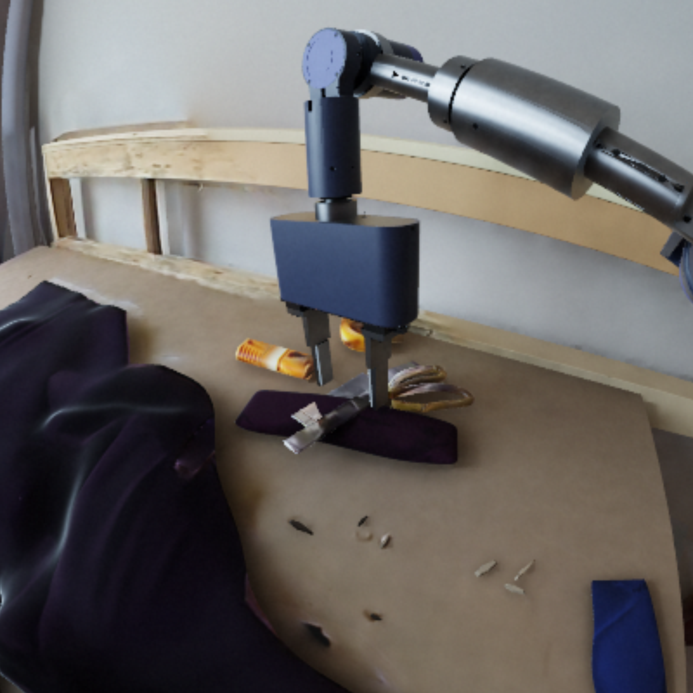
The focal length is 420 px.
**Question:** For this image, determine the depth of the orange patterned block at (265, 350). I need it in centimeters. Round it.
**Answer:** Looks like 51 cm.

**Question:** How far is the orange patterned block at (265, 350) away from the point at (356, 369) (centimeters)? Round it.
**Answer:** Looks like 12 cm.

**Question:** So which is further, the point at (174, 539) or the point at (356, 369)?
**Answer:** Farther: the point at (356, 369)

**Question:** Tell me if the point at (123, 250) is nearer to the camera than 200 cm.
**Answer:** yes

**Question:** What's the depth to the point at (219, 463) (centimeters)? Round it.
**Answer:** About 38 cm from the camera.

